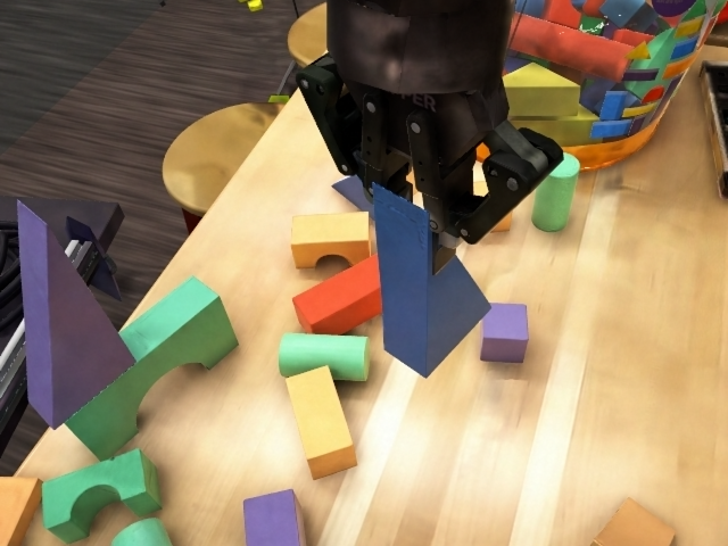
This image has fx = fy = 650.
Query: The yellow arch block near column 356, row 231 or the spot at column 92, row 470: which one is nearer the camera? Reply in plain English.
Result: The spot at column 92, row 470 is in front.
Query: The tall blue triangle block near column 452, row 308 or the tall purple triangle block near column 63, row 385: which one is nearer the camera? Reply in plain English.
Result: The tall blue triangle block is in front.
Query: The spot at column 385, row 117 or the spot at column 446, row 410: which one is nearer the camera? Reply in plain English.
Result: The spot at column 385, row 117 is in front.
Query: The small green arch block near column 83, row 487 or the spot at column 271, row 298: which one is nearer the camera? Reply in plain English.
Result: The small green arch block near column 83, row 487 is in front.
